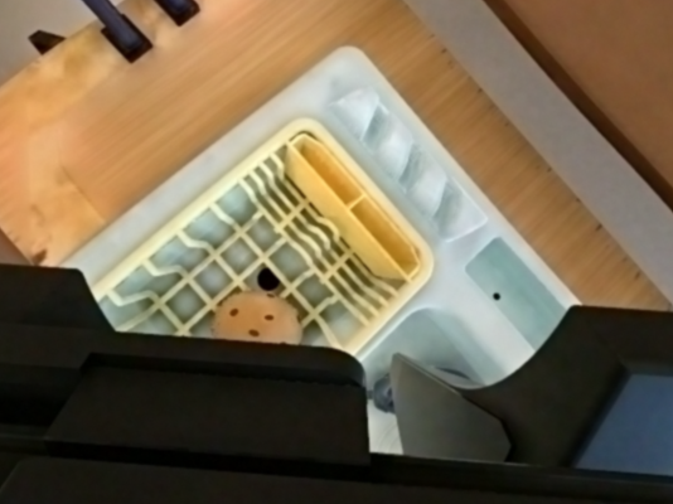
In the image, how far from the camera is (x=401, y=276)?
0.247m

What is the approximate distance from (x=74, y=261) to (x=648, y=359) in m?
0.256

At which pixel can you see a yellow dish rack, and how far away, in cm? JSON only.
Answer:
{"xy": [306, 168], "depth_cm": 23.3}

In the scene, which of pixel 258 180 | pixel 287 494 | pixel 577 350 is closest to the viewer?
pixel 287 494

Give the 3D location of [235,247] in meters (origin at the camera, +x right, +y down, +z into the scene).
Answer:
(-0.078, -0.008, 0.286)

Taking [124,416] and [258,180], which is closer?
[124,416]

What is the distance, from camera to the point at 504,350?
26.5 cm

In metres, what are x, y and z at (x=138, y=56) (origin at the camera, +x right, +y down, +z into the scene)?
(-0.167, -0.165, 0.289)

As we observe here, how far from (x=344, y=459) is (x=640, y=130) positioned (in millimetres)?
317

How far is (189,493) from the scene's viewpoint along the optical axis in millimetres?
33

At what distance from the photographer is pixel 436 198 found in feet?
0.769

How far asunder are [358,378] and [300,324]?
23.0 centimetres

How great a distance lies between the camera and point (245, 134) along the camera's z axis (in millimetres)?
231

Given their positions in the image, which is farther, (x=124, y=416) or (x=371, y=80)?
(x=371, y=80)

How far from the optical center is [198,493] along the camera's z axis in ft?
0.108

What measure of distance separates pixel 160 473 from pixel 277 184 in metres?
0.267

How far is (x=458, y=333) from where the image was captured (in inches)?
11.21

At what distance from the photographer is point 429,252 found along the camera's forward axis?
0.246m
